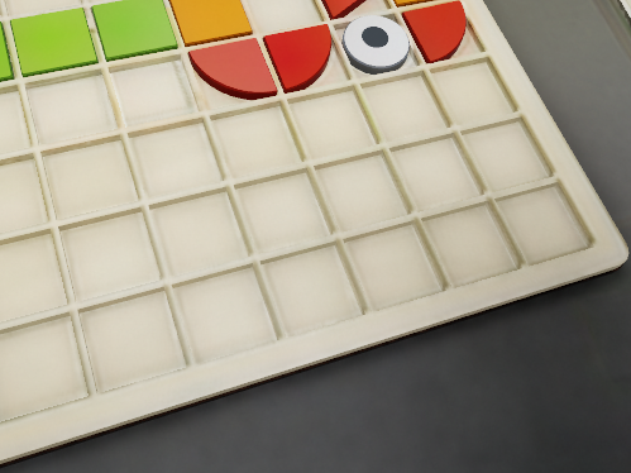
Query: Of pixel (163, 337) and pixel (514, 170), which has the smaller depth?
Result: pixel (163, 337)
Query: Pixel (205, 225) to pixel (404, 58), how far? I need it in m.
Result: 0.101 m
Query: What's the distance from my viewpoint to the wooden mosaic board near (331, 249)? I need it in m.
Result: 0.249 m
